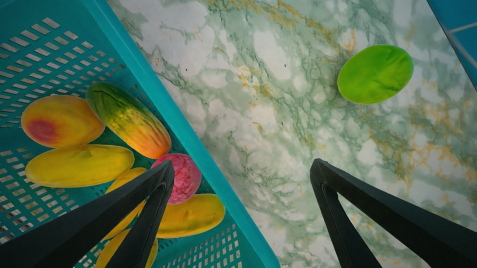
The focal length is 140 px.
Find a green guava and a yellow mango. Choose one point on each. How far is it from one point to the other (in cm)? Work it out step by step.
Green guava: at (370, 86), depth ≈ 17.3 cm
Yellow mango: at (70, 161), depth ≈ 16.8 cm
Offset in the image plane ≈ 37.7 cm
Depth offset = 17.3 - 16.8 = 0.5 cm
Straight-line distance = √(offset in the image plane² + depth offset²) = √(37.7² + 0.5²) = 37.7 cm
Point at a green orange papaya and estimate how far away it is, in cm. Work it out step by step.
Location: (109, 104)
Edge pixels: (115, 133), (142, 103)
Size in pixels = √((142 - 115)² + (133 - 103)²) = 40 px
Real size ≈ 4.9 cm
Distance = focal length · real size / size in pixels = 140 · 4.9 / 40 = 17.1 cm
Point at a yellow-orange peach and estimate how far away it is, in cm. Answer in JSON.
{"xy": [50, 130], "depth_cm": 15.0}
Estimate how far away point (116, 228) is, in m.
0.192
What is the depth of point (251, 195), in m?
0.247
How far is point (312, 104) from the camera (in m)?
0.233
